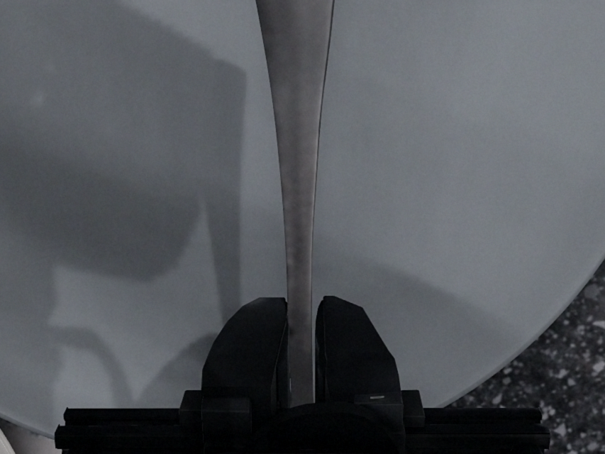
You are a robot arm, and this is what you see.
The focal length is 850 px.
(1) Measure the straight-line distance from the spot at pixel 395,120 to the silver fork at 298,64.
Solution: About 6.8 centimeters.
(2) How far is it from the spot at pixel 306,352 over to the spot at pixel 72,53?
Solution: About 11.2 centimeters.
(3) How far apart are the spot at pixel 205,268 and the spot at pixel 279,235 in real space, point to point?
Solution: About 2.5 centimeters.
